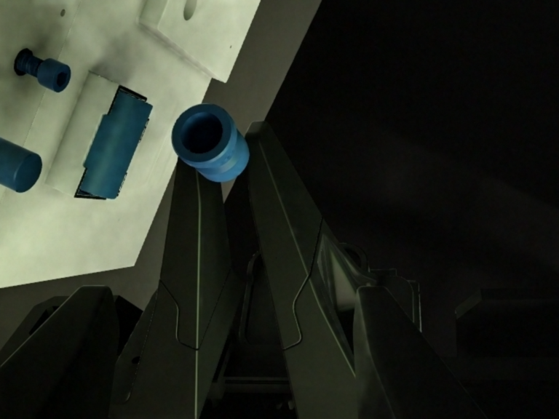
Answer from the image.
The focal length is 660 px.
(1) In terms of distance to the camera, which is greater: pixel x=517, y=344 or the small blue fastener at x=55, y=74?
Solution: The small blue fastener at x=55, y=74 is the farther one.
(2) Pixel x=164, y=313 and pixel x=149, y=169: how much farther off is the second one?
Solution: I'd say 12.6 in.
(3) Pixel x=51, y=17: less than 7.7 in from camera? (yes/no)
Solution: no
